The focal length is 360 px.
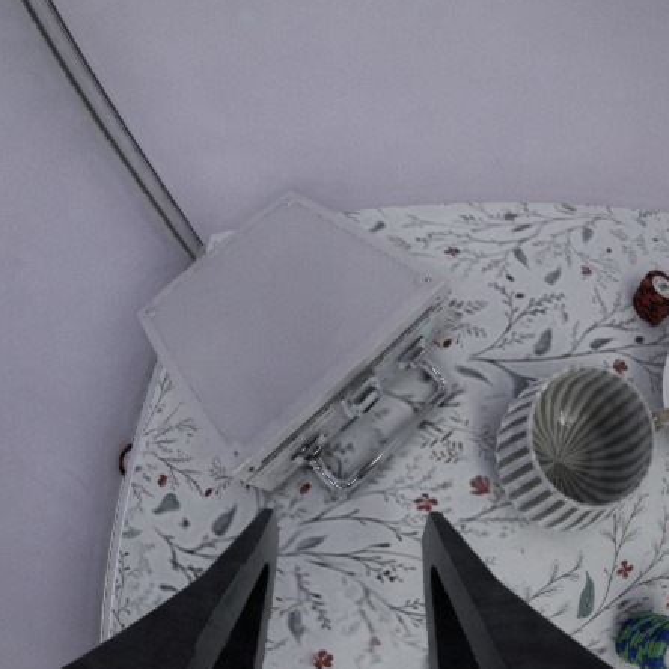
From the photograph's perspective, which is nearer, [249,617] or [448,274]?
[249,617]

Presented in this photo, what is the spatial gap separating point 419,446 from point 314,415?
0.084m

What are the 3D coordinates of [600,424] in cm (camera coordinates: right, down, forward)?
(19.4, 6.2, 20.4)

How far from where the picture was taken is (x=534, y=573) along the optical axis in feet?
0.579

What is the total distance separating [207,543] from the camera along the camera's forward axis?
239 mm

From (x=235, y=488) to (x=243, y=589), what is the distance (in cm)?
22.3

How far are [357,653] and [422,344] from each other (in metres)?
0.233

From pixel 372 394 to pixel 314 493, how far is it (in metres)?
0.088

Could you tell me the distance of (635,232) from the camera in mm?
300

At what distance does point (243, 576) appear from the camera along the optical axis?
2.30 inches

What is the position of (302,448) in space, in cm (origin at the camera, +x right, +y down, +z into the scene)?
(-2.2, 7.8, 23.6)

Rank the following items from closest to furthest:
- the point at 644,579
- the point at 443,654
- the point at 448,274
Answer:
the point at 443,654 → the point at 644,579 → the point at 448,274

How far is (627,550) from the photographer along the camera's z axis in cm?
16.0

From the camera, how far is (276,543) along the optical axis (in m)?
0.088

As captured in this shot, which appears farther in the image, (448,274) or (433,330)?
(448,274)

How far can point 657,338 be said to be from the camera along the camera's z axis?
235mm

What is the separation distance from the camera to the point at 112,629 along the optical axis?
20.3 centimetres
